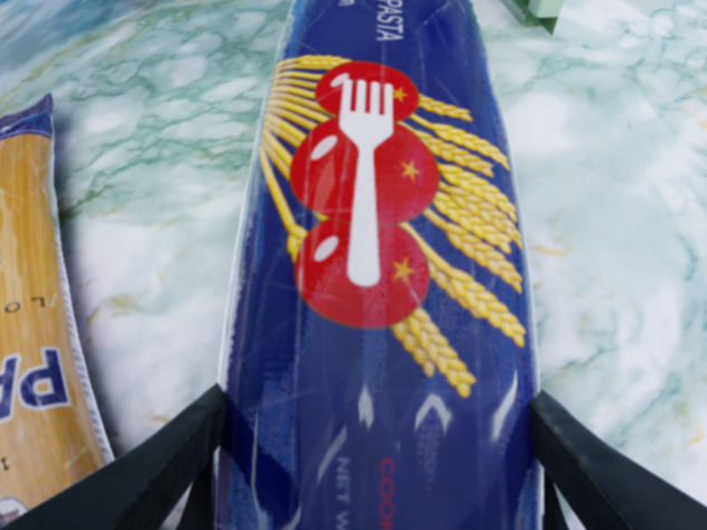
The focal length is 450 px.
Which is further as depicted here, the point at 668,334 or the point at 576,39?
the point at 576,39

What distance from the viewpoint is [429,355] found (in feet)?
0.272

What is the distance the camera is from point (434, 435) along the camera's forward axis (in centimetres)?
7.7

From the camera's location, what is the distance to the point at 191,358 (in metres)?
0.127

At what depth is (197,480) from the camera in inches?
3.39

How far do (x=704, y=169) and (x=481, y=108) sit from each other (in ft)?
0.392

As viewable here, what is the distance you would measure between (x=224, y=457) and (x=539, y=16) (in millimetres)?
206

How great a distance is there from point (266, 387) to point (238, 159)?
3.96 inches

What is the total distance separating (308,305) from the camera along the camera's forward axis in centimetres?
8.6

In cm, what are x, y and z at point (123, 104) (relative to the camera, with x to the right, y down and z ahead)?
(-10.6, -7.3, 17.7)

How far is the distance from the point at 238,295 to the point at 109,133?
127 millimetres

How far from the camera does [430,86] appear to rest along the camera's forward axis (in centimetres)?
11.7

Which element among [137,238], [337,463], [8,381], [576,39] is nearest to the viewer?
[337,463]

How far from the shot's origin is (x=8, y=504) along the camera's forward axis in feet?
0.257

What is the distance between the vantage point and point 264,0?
0.667 ft

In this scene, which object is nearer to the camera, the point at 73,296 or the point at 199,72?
the point at 73,296

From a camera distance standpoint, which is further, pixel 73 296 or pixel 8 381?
pixel 73 296

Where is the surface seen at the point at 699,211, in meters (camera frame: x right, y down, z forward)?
(0.136, -0.022, 0.138)

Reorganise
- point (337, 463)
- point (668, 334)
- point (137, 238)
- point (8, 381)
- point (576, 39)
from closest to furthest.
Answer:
point (337, 463)
point (8, 381)
point (668, 334)
point (137, 238)
point (576, 39)

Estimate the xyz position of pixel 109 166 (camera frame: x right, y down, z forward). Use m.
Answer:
(-0.101, -0.041, 0.162)

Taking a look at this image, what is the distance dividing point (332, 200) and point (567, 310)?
8.2 centimetres

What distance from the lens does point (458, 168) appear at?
0.104 meters
